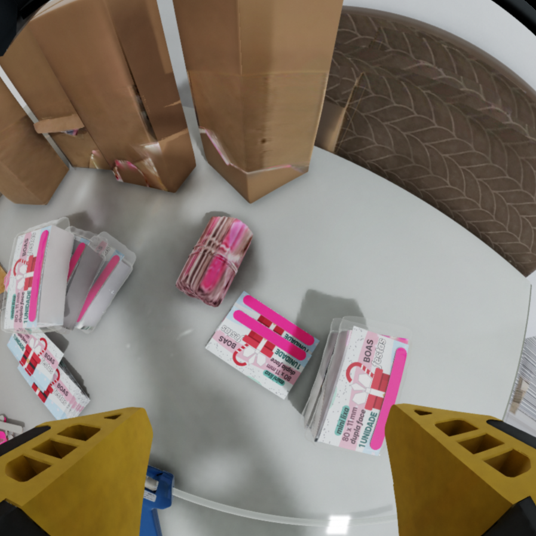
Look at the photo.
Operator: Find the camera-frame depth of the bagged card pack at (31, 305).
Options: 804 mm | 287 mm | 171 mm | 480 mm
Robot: 171 mm
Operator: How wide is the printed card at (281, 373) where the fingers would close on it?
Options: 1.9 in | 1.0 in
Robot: 1.9 in
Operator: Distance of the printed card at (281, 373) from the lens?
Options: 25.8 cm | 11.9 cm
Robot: 25.8 cm
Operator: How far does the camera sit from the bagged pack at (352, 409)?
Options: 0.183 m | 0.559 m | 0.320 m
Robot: 0.183 m
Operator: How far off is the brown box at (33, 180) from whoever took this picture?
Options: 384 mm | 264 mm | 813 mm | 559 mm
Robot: 264 mm
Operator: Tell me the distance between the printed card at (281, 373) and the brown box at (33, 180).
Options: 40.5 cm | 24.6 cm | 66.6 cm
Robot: 40.5 cm
